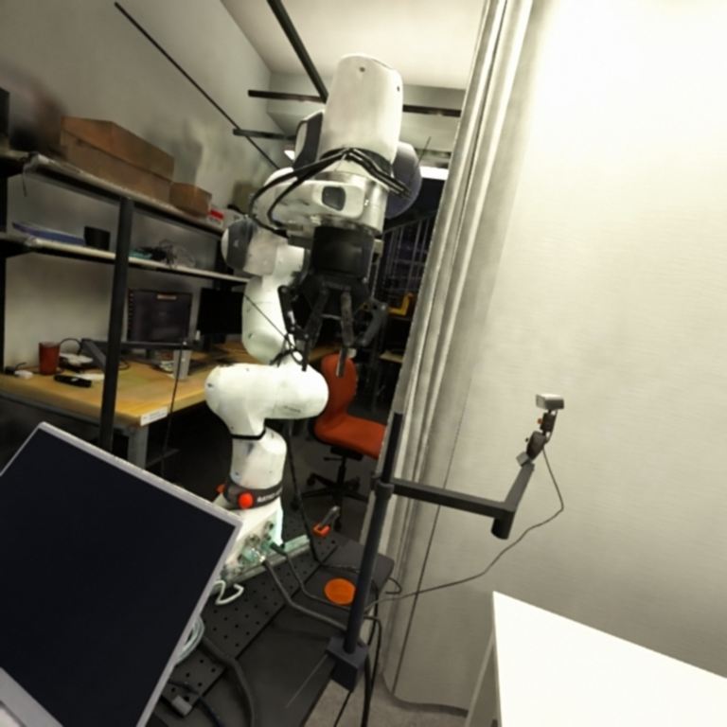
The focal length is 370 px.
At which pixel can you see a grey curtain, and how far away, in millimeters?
(444, 332), 1224 millimeters

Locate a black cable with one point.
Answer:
(338, 625)

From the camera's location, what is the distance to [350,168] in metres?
0.392

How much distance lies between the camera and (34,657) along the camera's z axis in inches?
15.94

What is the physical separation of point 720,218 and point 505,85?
701mm

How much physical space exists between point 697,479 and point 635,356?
16.45 inches

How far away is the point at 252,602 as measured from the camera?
702 millimetres

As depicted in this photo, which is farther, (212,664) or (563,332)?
(563,332)

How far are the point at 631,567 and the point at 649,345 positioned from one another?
2.320ft

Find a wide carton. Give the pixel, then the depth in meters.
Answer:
(95, 167), 1.739 meters

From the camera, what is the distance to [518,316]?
3.670ft

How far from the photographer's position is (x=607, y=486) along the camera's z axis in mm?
1155

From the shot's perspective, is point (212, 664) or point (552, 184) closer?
point (212, 664)

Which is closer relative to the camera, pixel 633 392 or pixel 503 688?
pixel 503 688

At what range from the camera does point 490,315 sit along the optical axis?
113.7 cm

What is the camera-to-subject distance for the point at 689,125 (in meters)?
1.002

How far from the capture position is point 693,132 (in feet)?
3.286

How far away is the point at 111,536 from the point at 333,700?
4.426ft

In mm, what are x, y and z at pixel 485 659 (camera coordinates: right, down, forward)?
(325, 791, 984)

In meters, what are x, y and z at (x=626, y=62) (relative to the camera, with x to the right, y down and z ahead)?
(0.728, -0.836, 1.021)
